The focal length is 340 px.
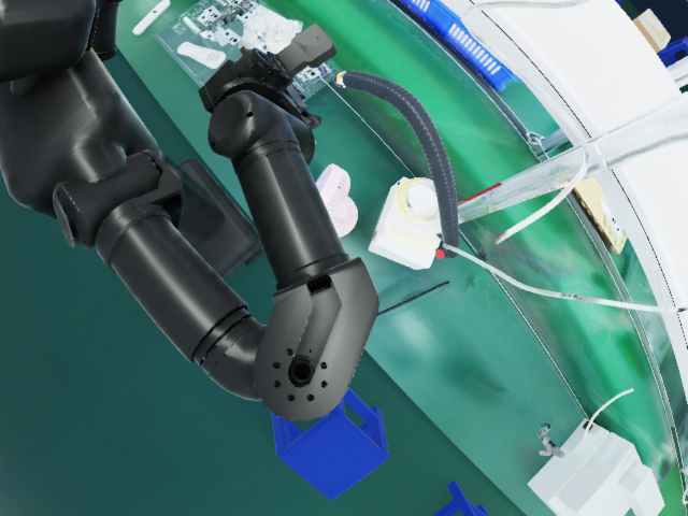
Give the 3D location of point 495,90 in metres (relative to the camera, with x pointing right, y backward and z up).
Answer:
(0.437, -0.833, 0.484)

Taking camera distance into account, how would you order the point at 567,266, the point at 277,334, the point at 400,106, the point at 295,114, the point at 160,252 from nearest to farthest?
the point at 277,334, the point at 160,252, the point at 295,114, the point at 400,106, the point at 567,266

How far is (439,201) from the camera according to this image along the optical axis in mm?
564

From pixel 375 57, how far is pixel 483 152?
403mm

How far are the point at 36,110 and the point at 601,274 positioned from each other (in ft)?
4.559

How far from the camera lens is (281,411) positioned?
0.240m

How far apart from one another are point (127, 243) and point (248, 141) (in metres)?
0.159

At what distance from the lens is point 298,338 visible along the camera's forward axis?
0.251 meters

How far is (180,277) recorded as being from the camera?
290 millimetres

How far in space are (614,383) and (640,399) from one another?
24.0cm

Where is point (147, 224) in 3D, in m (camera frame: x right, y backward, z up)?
(-0.199, -0.304, 0.034)

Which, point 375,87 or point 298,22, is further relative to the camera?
point 298,22

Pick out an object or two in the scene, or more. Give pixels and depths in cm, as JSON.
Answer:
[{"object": "white remote back cover", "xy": [155, 13], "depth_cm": 74.3}, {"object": "white box", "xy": [427, 242], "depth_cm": 69.3}]

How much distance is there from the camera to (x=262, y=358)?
25.0cm

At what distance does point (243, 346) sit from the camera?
0.936 feet

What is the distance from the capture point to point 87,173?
292mm

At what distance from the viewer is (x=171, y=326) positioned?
0.282 meters

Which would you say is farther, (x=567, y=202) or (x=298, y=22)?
(x=567, y=202)
